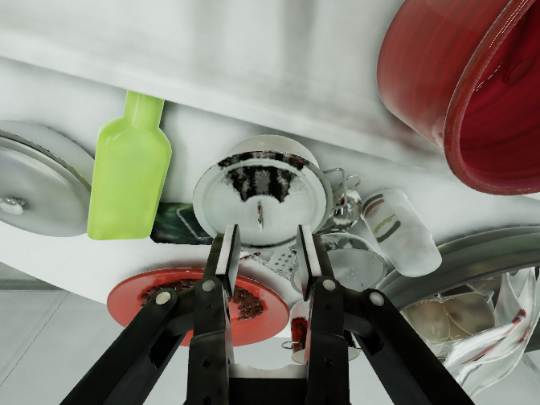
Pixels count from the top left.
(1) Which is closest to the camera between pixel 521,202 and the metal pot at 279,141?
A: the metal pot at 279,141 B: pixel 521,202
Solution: A
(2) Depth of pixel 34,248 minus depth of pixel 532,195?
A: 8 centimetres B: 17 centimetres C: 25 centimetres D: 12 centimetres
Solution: A
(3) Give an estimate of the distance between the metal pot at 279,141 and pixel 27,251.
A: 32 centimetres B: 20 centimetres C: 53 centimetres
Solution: A
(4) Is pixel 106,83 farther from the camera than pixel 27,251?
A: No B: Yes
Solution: A
